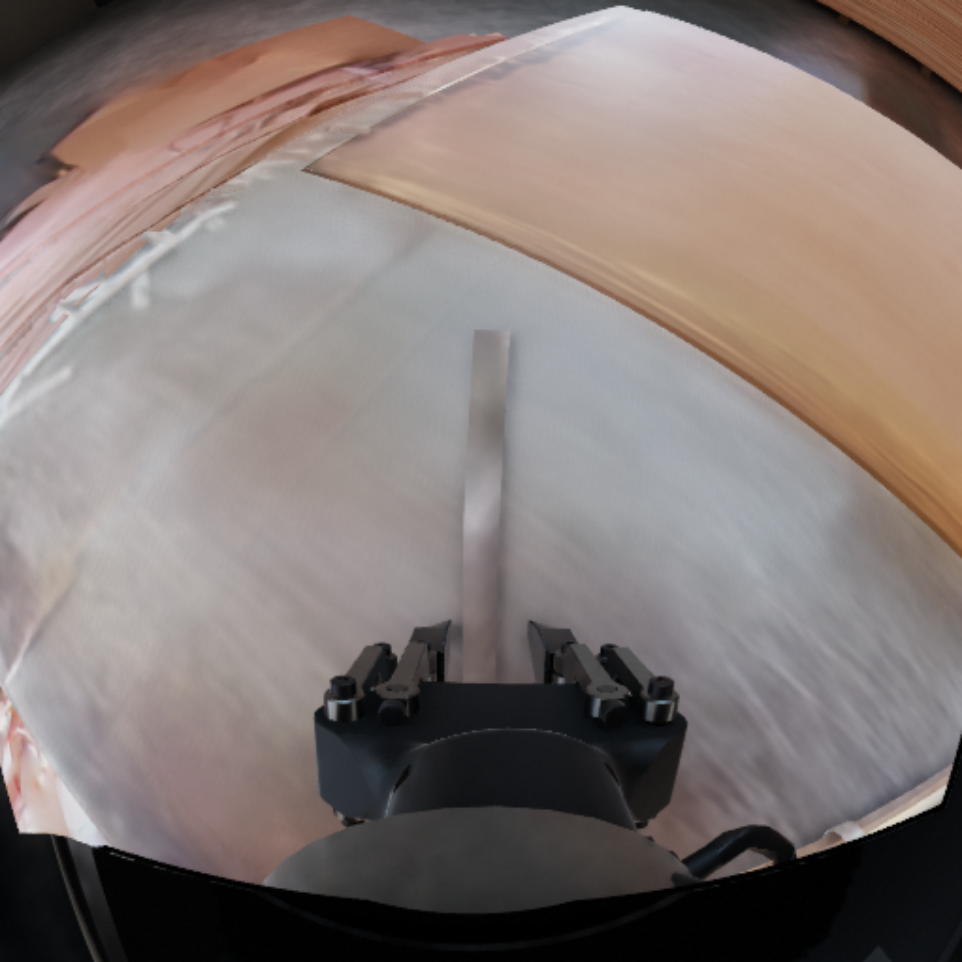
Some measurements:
> Before approaching the point at (516,503), how far must I move horizontally and vertically to be lined up? Use m. Format: JSON Count right and up as positive.
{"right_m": 0.013, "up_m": 0.054}
> Say how far the tool tip is from the point at (629,200). Use m. Format: JSON
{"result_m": 0.313}
> how far forward must the claw go to be level with the point at (516,503)
Use m. Format: JSON
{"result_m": 0.024}
